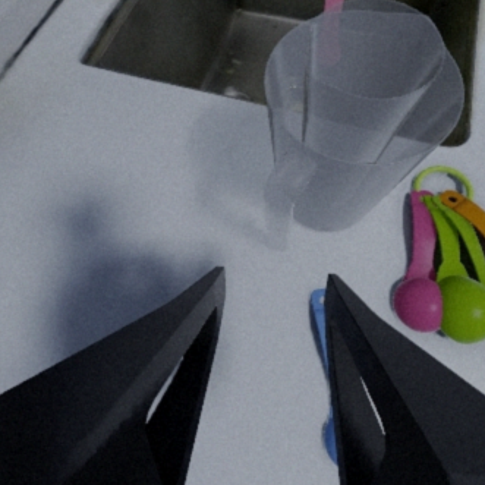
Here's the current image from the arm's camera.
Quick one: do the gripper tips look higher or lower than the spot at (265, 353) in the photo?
higher
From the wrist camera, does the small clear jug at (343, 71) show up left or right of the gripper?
right
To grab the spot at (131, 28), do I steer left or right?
left
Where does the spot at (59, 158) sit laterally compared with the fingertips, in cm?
20.2 cm left
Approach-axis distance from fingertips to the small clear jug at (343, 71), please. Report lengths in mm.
105 mm
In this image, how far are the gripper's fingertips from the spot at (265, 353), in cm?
12.3 cm
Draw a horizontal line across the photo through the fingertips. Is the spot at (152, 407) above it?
nope
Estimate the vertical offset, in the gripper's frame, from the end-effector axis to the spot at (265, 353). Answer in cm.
11.1 cm down
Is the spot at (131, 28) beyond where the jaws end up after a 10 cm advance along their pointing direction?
yep
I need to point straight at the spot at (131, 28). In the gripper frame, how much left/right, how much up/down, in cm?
18.5 cm left / 9.7 cm up
